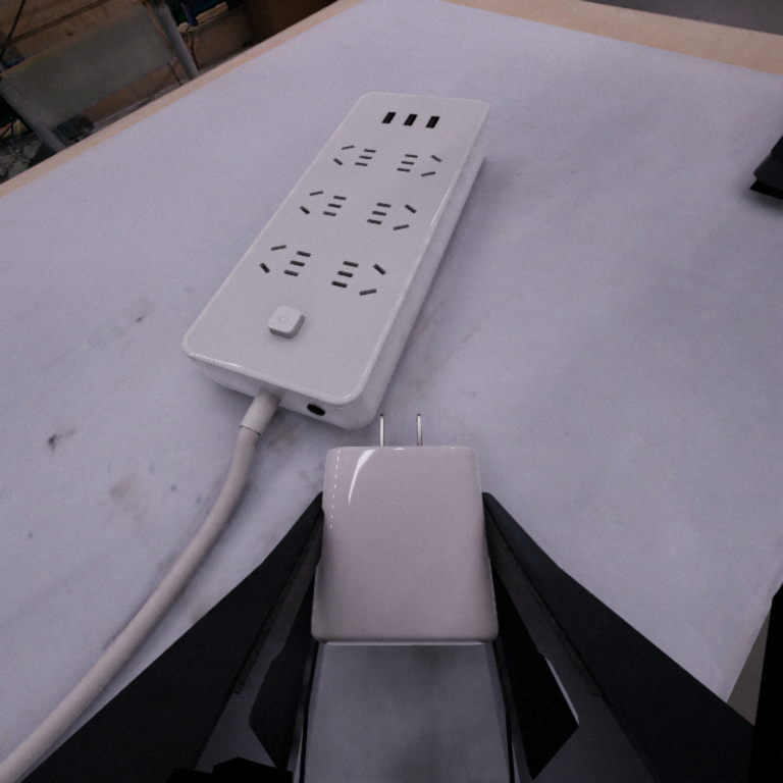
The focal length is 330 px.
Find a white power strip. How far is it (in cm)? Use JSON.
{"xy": [354, 253], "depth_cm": 15.6}
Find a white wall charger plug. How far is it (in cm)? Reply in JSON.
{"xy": [386, 510], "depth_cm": 9.0}
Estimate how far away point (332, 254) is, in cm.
15.7
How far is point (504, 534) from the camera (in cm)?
8.3
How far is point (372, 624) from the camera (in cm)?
7.8
